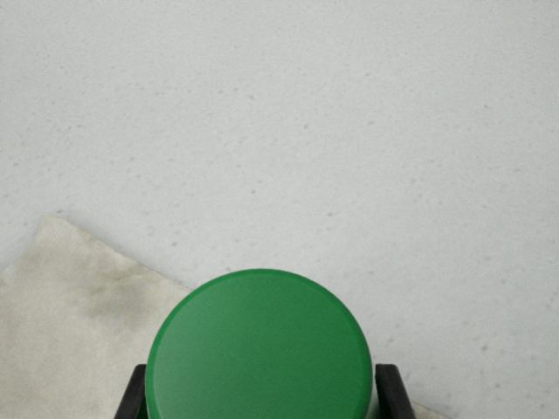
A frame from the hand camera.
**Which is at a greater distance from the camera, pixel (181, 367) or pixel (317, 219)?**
pixel (317, 219)

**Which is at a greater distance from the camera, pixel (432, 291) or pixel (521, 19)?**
pixel (521, 19)

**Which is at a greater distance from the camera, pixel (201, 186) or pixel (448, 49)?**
pixel (448, 49)

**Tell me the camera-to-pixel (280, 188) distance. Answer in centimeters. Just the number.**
31

